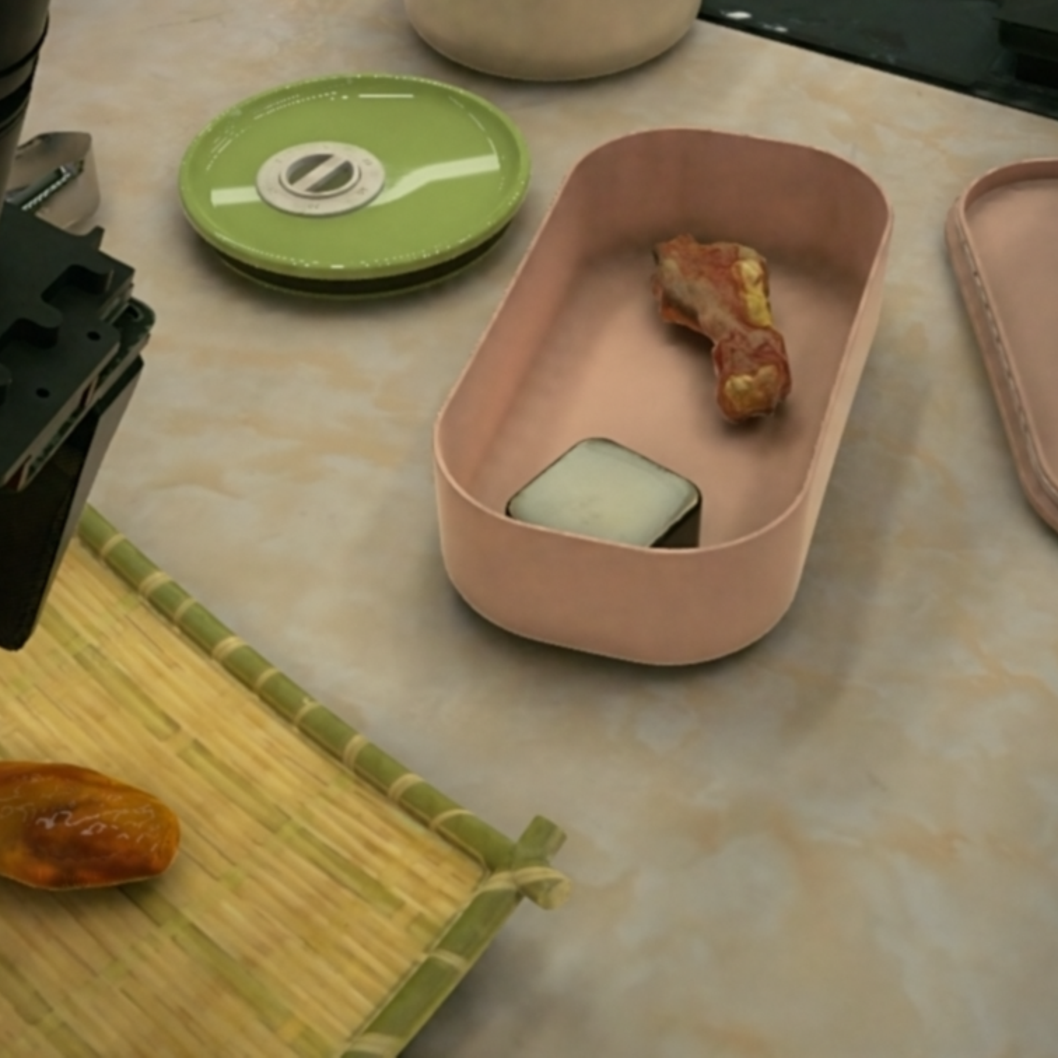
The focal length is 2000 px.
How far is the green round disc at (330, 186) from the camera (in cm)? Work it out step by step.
True size ~ 11.5 cm
Edges: (178, 186), (528, 186)
Size in the image = 528 - 178 = 350 px
Distance = focal length * true size / size in the image = 2000 * 11.5 / 350 = 65.7 cm
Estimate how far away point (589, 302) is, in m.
0.632
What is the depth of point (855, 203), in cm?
61.6
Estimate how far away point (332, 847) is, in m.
0.465
